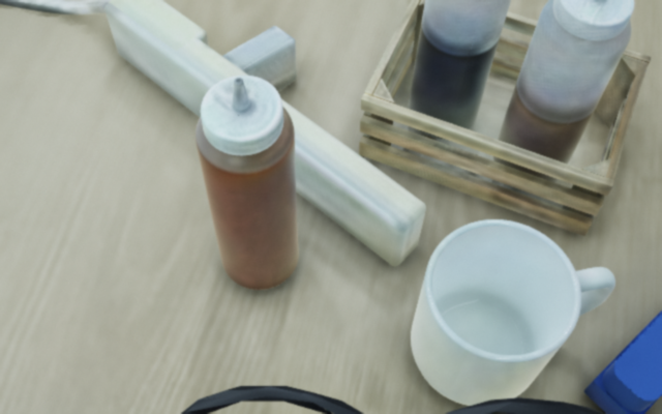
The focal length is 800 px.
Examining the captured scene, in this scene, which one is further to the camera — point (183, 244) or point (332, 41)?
point (332, 41)

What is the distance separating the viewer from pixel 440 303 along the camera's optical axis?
48.2cm

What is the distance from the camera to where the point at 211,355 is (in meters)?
0.47

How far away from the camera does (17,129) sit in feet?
1.81

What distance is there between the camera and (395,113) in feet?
1.61

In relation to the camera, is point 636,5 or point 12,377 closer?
point 12,377

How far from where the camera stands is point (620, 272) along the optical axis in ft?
1.66

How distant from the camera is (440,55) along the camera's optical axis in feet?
1.57

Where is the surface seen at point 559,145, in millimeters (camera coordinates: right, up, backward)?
(138, 37, -482)

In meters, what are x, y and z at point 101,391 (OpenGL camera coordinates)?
(-0.132, -0.106, -0.460)

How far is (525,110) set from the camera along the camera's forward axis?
0.47m

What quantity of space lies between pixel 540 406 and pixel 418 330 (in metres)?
0.22

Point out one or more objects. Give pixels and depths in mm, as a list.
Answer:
- red brown sauce bottle [246,242]: 438 mm
- white mug [500,282]: 468 mm
- white power strip [365,212]: 477 mm

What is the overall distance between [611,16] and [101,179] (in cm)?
33.1

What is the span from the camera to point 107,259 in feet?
1.65

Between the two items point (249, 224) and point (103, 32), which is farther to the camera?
point (103, 32)

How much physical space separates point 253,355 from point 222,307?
0.120 ft

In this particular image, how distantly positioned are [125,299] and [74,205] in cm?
7.8
